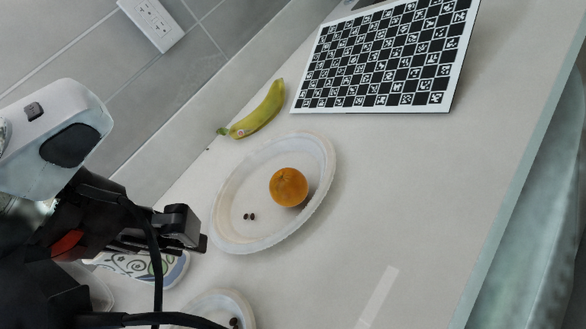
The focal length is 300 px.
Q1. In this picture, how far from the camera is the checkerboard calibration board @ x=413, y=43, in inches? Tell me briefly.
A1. Around 17.0 inches.

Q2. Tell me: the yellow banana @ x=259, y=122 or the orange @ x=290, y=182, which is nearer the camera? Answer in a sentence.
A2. The orange is in front.

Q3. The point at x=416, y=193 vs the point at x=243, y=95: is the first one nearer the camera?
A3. yes

